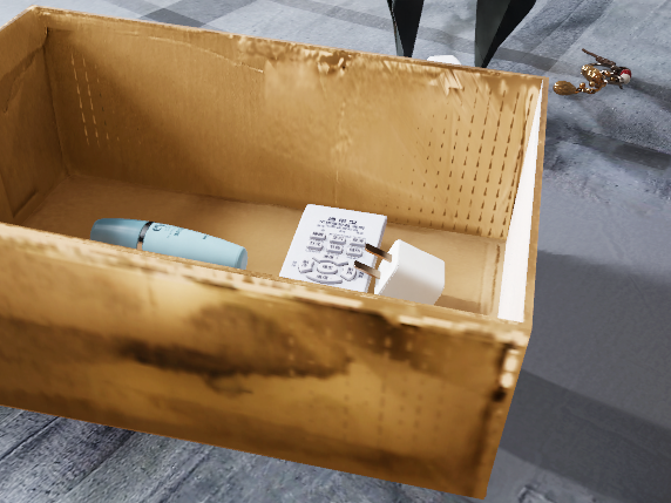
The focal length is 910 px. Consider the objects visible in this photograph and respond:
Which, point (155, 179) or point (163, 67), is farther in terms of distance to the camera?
point (155, 179)

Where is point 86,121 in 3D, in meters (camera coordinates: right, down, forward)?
(-0.157, -0.082, 0.567)

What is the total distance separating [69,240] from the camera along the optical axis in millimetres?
340

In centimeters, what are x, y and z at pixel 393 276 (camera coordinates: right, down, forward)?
(3.0, 1.3, 46.9)

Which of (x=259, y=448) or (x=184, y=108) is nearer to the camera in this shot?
(x=259, y=448)

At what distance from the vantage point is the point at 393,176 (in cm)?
54.4

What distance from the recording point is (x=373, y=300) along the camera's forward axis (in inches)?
12.65

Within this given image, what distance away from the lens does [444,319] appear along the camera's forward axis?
1.047ft

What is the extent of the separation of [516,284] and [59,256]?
0.187 m

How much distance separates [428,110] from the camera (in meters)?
0.514

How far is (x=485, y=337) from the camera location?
0.320 metres

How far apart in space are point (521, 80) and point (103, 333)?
0.859 feet

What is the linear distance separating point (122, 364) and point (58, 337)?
2.9 cm

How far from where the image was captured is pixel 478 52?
0.681m

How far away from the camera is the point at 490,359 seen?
1.075ft

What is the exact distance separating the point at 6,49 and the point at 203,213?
0.485ft
